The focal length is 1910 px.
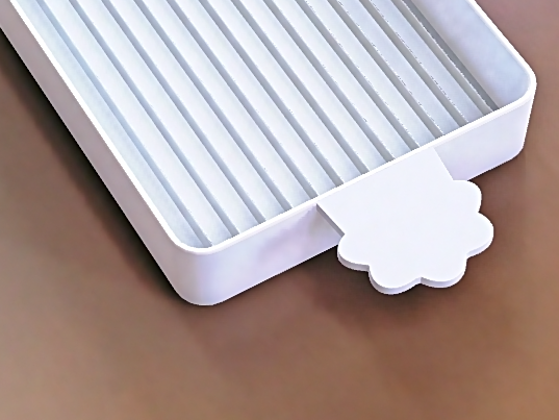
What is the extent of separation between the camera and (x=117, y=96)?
0.25m

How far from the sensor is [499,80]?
0.24 meters

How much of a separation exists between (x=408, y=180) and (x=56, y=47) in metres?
0.06

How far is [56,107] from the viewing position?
24.6 centimetres

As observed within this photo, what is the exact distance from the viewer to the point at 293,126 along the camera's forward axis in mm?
245

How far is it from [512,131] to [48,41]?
63 mm

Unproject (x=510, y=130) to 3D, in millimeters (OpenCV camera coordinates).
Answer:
(29, -10, 237)

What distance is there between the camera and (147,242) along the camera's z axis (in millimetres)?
234

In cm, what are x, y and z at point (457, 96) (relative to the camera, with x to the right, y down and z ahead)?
(2.3, -1.5, 24.8)

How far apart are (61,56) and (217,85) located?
21 mm

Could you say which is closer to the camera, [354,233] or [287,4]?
[354,233]

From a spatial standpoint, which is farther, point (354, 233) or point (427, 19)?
point (427, 19)

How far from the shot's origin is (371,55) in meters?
0.25

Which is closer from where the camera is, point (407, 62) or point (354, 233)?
point (354, 233)

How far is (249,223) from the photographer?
23.7 centimetres

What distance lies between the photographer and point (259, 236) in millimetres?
223

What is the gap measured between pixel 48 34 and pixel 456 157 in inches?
2.28
